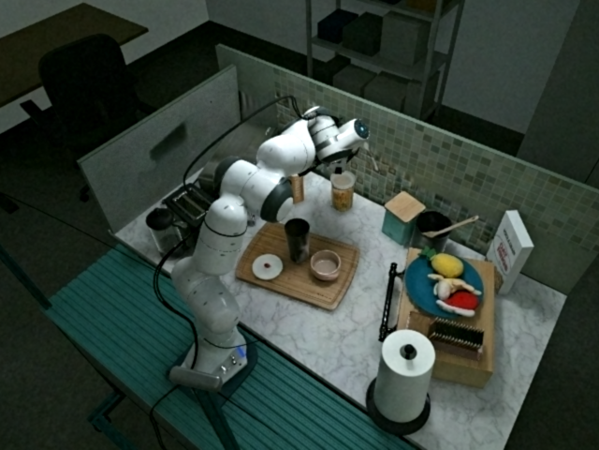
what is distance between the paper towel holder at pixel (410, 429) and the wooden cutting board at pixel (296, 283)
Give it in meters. 0.62 meters
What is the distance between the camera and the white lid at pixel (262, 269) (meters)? 1.71 meters
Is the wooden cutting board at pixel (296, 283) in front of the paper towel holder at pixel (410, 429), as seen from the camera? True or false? false
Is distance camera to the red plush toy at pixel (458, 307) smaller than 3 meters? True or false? true
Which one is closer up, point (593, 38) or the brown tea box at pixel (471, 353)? the brown tea box at pixel (471, 353)
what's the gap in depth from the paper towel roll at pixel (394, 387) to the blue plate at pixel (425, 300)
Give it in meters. 0.26 meters
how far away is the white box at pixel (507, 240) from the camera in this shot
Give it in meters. 1.52 meters
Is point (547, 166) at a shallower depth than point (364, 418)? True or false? false
